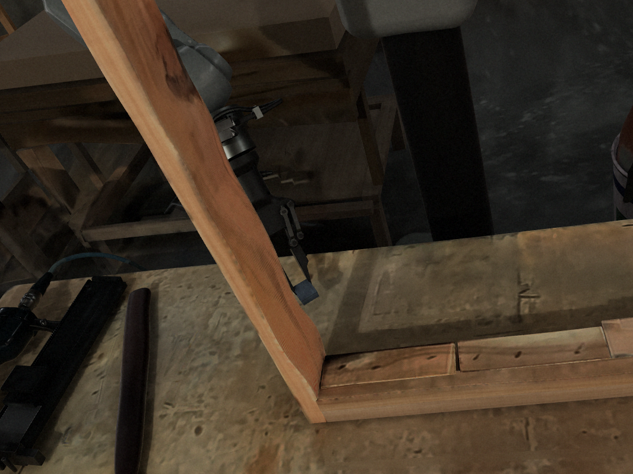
Measure the light wood block located at column 581, row 339 for me, longest side. I need it in centimetres. Round it.
Answer: Roughly 16 cm
So which is further, the blue air hose located at column 123, row 259 or the hammer located at column 132, row 372?
Answer: The blue air hose
depth of the black pneumatic nail gun located at column 48, row 385
I need it in centimetres. Round it.
Answer: Roughly 86 cm
